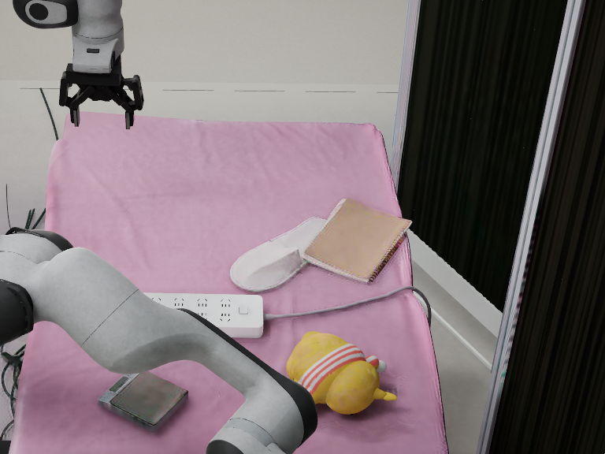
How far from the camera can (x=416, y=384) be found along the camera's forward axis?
7.899ft

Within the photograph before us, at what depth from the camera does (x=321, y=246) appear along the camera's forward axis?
268.5 centimetres

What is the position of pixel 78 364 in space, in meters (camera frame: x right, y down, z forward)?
(-0.394, 0.242, 2.399)

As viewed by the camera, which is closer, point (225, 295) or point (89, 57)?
point (89, 57)

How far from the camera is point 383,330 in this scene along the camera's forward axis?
2516 mm

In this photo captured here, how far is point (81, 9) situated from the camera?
2268mm

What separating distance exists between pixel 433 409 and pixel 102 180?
0.902 m

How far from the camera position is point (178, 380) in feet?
7.815

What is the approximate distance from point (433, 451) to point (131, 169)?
0.967 m

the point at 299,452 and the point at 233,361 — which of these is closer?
the point at 233,361

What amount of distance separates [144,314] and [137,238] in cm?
89.5

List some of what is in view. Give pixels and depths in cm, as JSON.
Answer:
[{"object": "yellow plush toy", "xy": [320, 366], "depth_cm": 229.9}, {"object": "brown notebook", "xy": [341, 243], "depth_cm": 269.8}, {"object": "white slipper", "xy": [260, 268], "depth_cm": 260.1}, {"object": "power strip cable", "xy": [317, 312], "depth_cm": 253.2}, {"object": "digital kitchen scale", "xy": [150, 409], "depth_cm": 229.5}]

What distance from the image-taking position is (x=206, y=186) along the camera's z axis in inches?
111.92

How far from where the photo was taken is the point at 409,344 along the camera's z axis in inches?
98.05

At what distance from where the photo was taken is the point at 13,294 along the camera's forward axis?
179.8 centimetres

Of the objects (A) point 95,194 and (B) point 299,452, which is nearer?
(B) point 299,452

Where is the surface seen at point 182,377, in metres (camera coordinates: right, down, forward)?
(-0.210, 0.264, 2.387)

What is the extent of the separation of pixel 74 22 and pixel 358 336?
2.486ft
